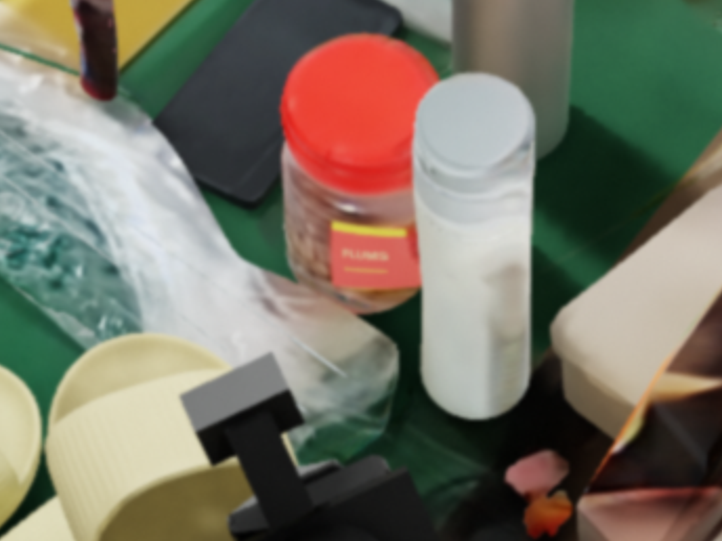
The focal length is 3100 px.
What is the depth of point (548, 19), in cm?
161.5
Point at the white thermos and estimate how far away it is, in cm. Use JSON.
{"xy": [460, 380], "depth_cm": 159.3}
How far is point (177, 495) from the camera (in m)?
1.412
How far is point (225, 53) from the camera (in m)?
1.752
